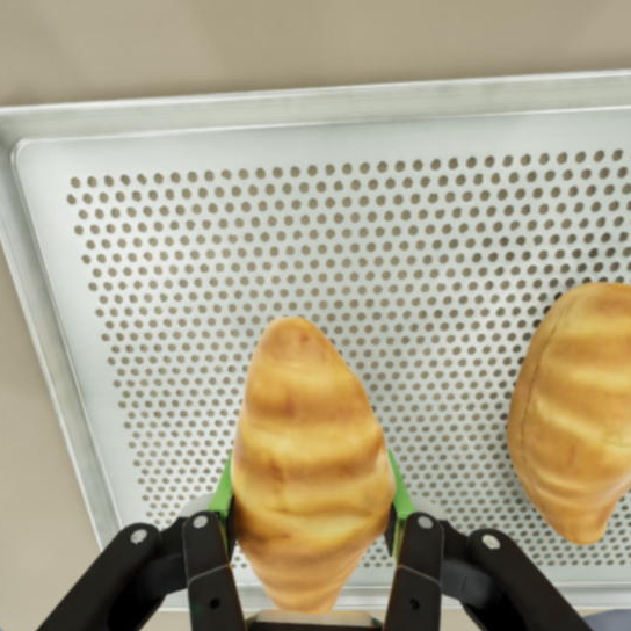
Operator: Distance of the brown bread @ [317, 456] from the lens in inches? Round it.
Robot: 4
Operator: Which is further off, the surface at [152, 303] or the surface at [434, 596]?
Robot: surface at [152, 303]
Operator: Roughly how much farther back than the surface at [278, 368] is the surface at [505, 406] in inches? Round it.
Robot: 3
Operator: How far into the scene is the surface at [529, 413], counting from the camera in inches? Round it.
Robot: 6
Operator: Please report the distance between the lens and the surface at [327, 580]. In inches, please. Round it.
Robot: 4
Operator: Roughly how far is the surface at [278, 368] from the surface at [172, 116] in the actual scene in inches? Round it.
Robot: 5
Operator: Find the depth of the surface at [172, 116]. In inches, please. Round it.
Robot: 6
